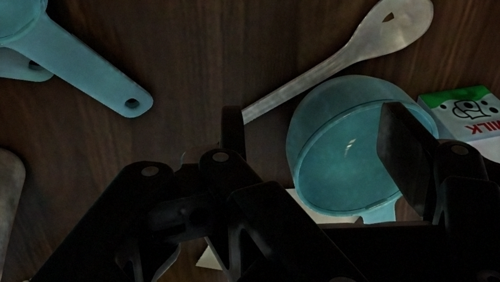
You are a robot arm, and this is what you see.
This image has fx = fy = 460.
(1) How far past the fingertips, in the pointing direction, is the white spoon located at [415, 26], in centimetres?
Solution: 12.0 centimetres
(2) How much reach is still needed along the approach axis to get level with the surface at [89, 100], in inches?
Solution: 4.1 inches
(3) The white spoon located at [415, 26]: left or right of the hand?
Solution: right
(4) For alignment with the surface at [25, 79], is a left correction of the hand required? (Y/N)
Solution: Y
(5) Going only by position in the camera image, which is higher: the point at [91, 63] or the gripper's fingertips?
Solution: the point at [91, 63]
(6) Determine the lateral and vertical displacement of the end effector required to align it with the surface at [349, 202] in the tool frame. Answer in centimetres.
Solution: right: 5.2 centimetres, then down: 10.7 centimetres
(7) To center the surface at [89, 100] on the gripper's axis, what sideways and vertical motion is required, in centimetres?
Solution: left: 11.2 centimetres, then down: 3.1 centimetres
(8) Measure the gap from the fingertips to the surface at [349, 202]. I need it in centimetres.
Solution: 15.3 centimetres
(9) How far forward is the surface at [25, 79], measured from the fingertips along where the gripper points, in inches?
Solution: 3.3 inches
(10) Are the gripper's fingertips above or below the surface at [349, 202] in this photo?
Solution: above
